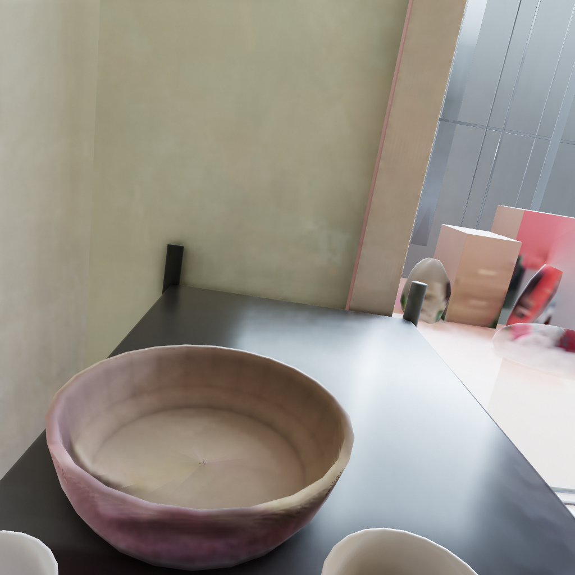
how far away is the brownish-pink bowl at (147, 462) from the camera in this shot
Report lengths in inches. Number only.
11.1
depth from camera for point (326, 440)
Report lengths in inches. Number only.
11.8
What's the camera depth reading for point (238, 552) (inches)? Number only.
8.3
